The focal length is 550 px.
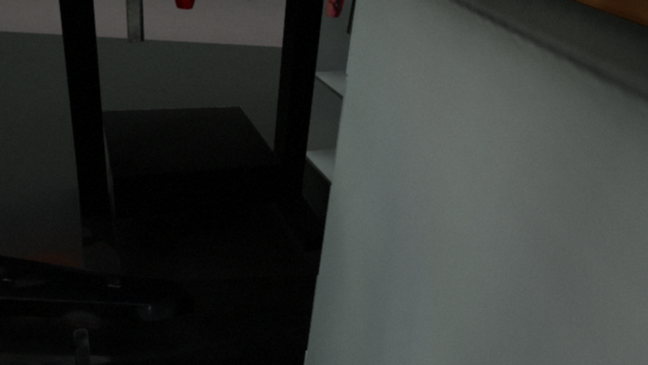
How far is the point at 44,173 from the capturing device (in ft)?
5.496

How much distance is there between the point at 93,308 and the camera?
102.5 cm

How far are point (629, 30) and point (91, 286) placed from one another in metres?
1.042

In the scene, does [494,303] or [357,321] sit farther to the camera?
[357,321]

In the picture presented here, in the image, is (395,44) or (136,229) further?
(136,229)

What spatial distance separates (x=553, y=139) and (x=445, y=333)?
170 mm

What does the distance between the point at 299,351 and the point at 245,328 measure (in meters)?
0.133

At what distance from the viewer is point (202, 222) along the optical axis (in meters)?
1.544

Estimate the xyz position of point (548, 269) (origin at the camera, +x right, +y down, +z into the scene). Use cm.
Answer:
(11.2, 4.3, 27.4)

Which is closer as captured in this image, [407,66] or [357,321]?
[407,66]

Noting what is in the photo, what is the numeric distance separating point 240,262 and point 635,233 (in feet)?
4.093

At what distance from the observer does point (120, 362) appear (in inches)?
42.72

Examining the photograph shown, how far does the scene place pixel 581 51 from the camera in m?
0.251

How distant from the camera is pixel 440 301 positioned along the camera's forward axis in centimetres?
38.8

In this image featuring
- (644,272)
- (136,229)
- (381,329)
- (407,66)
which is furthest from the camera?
(136,229)

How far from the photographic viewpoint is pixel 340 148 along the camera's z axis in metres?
0.628

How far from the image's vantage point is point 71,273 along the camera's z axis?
1083 mm

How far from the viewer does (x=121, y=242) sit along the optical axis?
4.670ft

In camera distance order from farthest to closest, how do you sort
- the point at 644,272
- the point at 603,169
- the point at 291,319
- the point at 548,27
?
1. the point at 291,319
2. the point at 548,27
3. the point at 603,169
4. the point at 644,272

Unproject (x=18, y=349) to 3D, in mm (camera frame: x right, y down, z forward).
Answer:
(-601, 328, 1083)

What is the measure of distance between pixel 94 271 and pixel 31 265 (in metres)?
0.123

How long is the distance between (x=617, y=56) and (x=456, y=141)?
141mm

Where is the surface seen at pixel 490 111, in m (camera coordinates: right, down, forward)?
(0.098, -0.042, 0.324)
